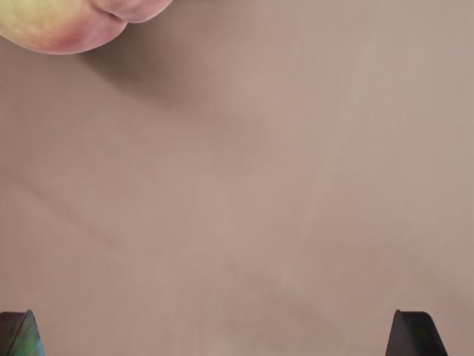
Q: how far is the hand from point (312, 83) at the finger tips
Tell me briefly.
A: The Euclidean distance from the gripper fingertips to point (312, 83) is 13.3 cm.
Q: Aligning with point (87, 323). Lateral correction? Vertical correction? Tell me briefly.
A: To point right at point (87, 323), I need to shift 9.3 cm left and 14.6 cm down.
Q: Is the arm lined up on point (330, 170), give or take 3 cm? Reply YES or NO.
A: NO
Q: How much does the wrist need to advance for the fingertips to be even with point (87, 323)? Tell me briefly.
A: Along where the gripper points, the separation between its tips and point (87, 323) is 13.0 cm.
Q: What distance along the pointing axis separates the jaws from point (330, 170)? Tell me briefly.
A: The approach-axis offset between the TCP and point (330, 170) is 12.6 cm.
